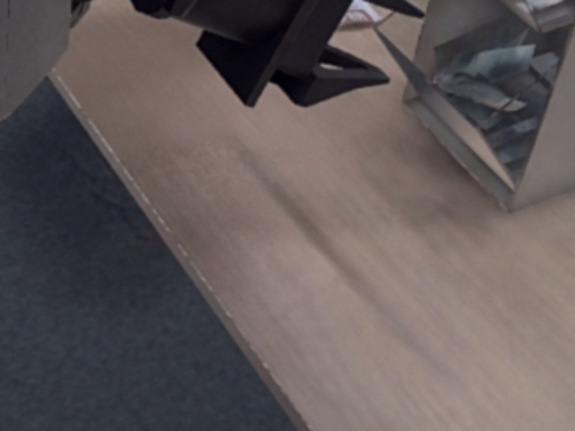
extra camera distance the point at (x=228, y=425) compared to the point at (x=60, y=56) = 1.048 m
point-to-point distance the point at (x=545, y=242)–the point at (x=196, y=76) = 0.296 m
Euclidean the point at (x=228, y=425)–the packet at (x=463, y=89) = 0.893 m
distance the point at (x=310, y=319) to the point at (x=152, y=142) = 0.203 m
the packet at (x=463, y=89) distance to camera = 0.772 m
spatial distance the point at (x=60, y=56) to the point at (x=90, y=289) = 1.271 m
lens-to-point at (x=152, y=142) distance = 0.846 m
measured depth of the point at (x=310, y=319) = 0.713 m
